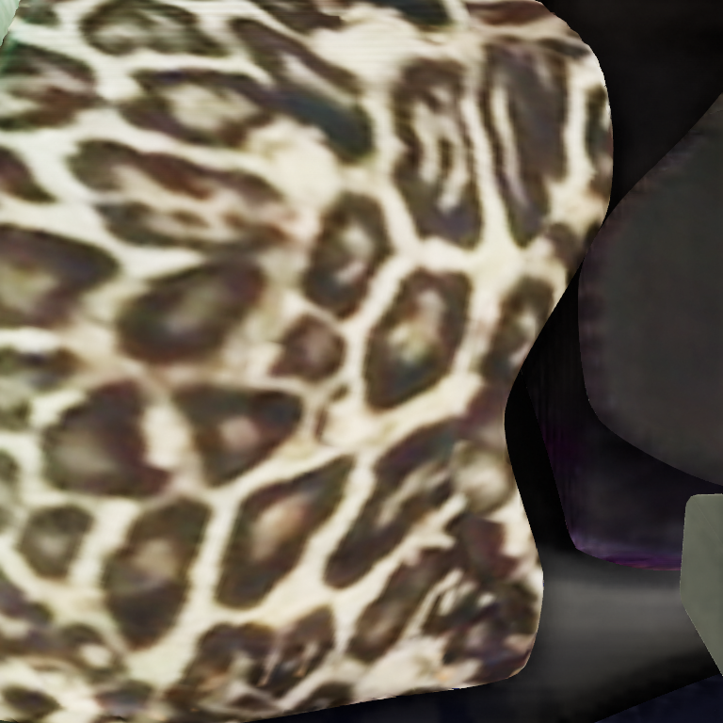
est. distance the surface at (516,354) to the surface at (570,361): 0.8 in
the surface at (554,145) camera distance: 5.2 in
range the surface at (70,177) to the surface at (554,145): 4.3 in
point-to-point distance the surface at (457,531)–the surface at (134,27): 6.0 in
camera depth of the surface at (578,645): 6.3 in
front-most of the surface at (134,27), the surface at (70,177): The surface at (70,177)
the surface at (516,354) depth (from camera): 5.0 in
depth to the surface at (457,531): 5.1 in
